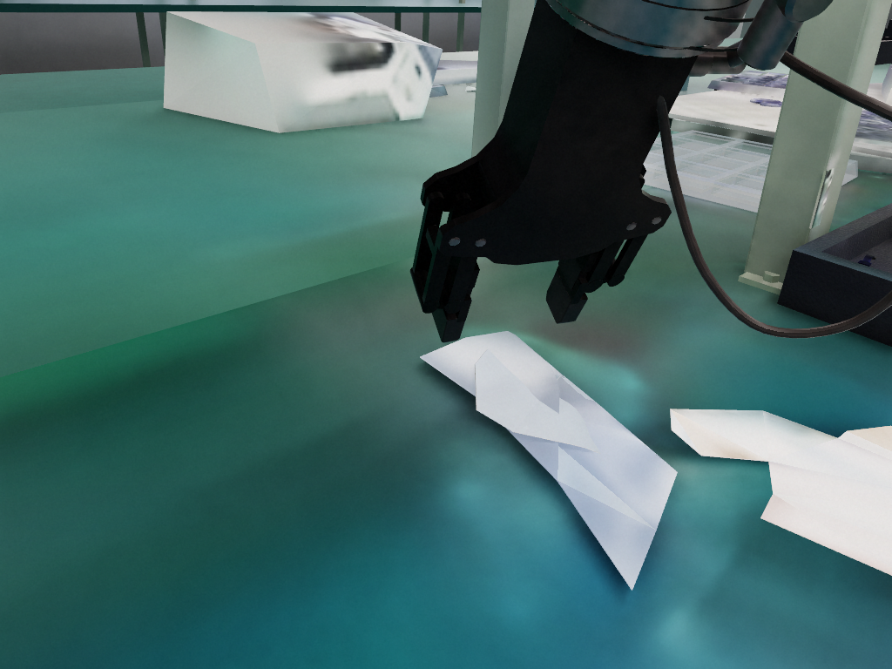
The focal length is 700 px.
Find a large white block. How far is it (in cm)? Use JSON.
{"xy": [265, 64], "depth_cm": 82.6}
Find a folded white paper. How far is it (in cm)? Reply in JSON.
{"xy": [620, 518], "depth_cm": 26.3}
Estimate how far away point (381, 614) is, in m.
0.23
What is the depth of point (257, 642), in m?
0.22
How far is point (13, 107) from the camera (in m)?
0.91
